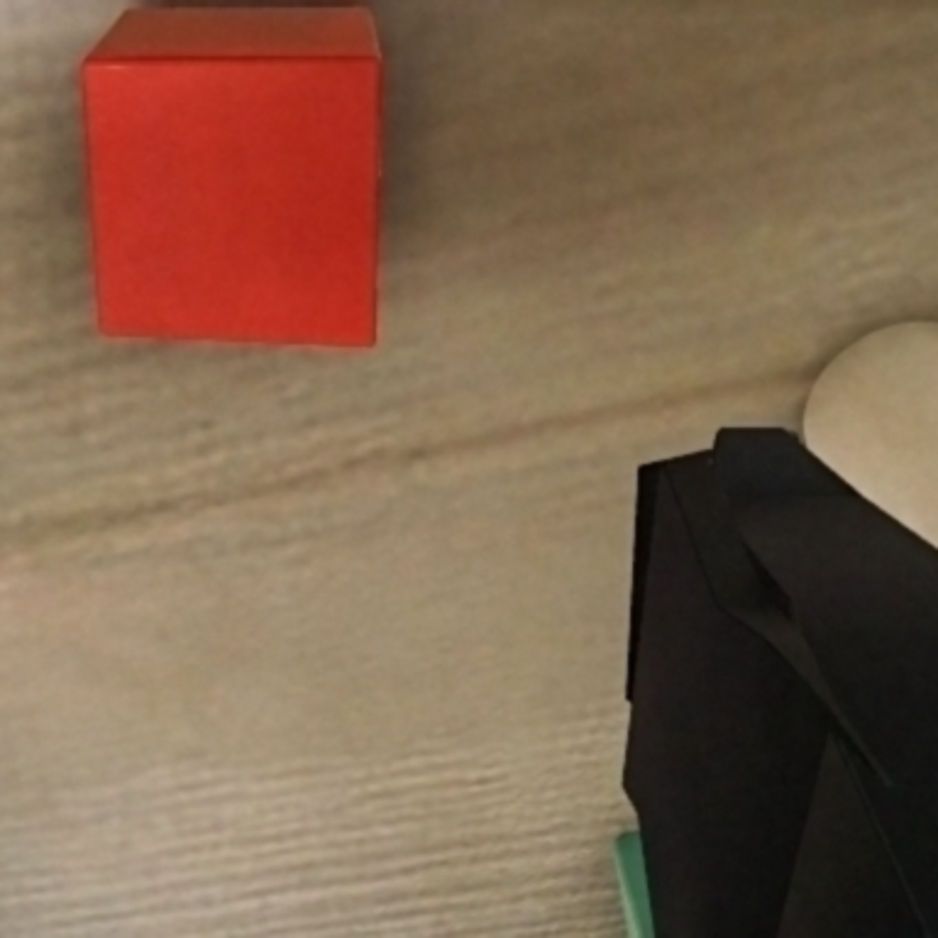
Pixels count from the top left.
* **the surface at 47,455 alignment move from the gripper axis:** 3.3cm to the left and 3.5cm down
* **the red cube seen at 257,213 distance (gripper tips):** 5.2cm
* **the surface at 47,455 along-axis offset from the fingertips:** 8.1cm
